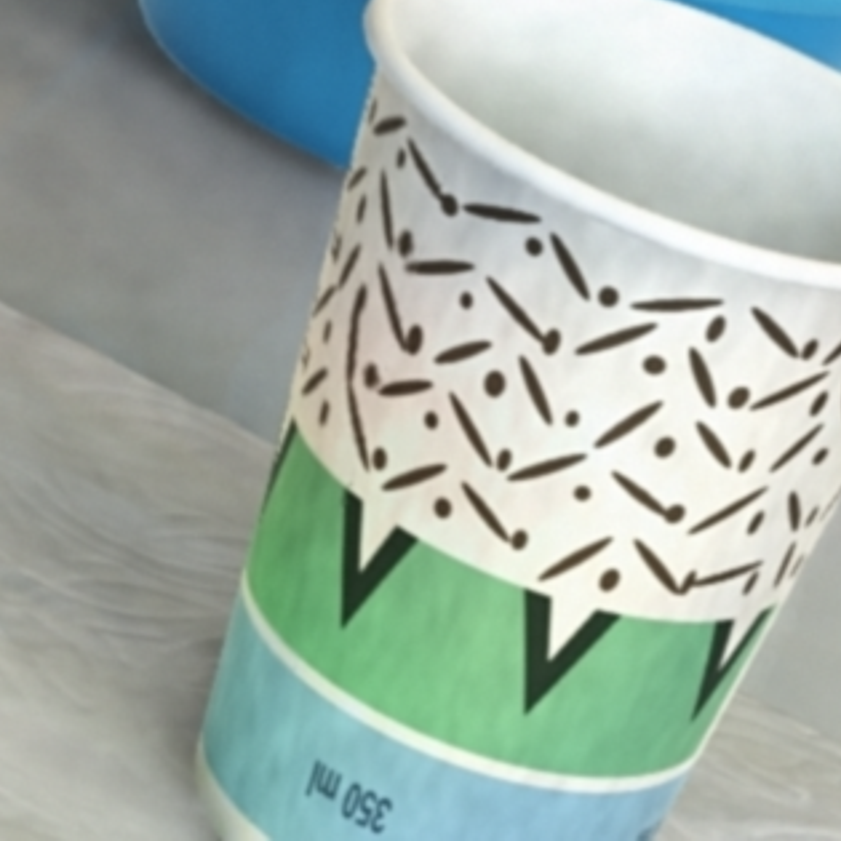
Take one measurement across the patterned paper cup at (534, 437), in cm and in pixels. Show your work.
Actual span ≈ 7.2 cm
Edges: (294, 383), (835, 506)
Apparent span = √((835 − 294)² + (506 − 383)²) = 555 px
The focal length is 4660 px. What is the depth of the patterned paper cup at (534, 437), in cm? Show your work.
Depth = focal length × actual span / apparent span = 4660 × 7.2 / 555 = 60.5 cm
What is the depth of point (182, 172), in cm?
84.7
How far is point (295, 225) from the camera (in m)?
0.842
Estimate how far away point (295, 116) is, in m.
0.870
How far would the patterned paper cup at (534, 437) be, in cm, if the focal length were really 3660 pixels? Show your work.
Depth = focal length × actual span / apparent span = 3660 × 7.2 / 555 = 47.5 cm
